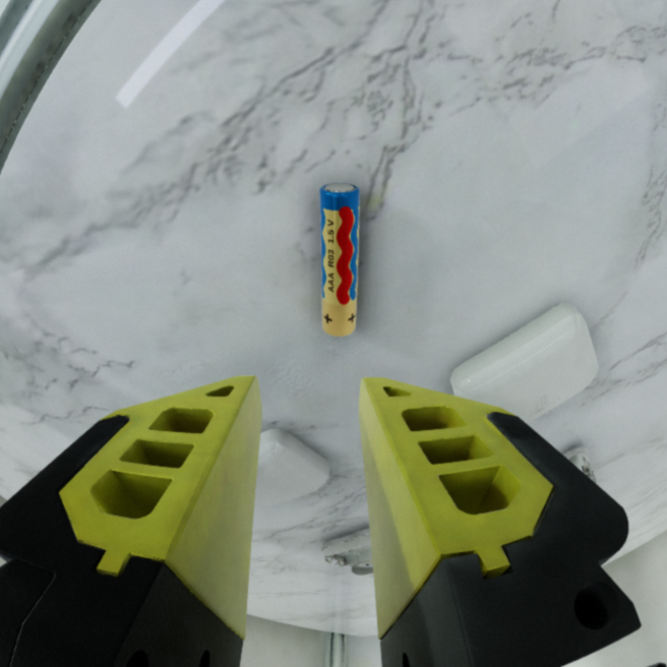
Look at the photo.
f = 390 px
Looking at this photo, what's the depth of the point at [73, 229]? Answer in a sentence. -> Its depth is about 102 millimeters.
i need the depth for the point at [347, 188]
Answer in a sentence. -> The camera is 90 millimeters from the point at [347, 188].
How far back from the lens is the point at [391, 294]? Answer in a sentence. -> It's about 117 millimeters away.
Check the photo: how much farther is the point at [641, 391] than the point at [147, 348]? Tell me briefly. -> Looks like 21 millimeters.
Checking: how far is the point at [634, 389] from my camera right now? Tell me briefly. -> Roughly 151 millimeters.
